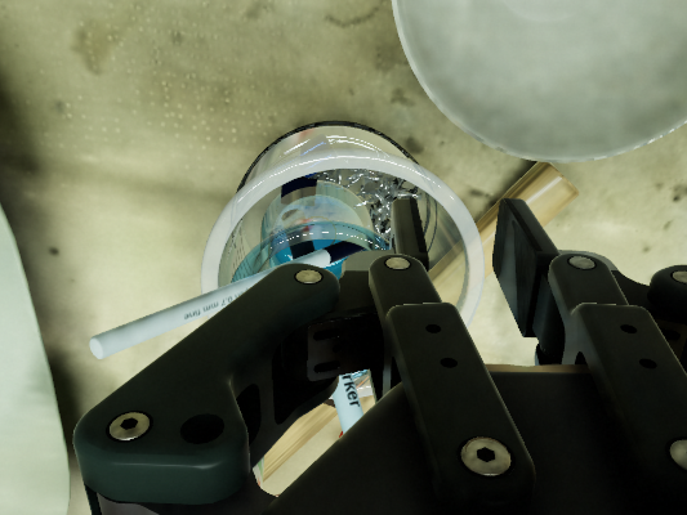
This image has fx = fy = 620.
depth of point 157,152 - 27 cm
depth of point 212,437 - 9 cm
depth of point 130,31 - 25 cm
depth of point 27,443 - 29 cm
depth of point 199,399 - 9 cm
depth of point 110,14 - 24 cm
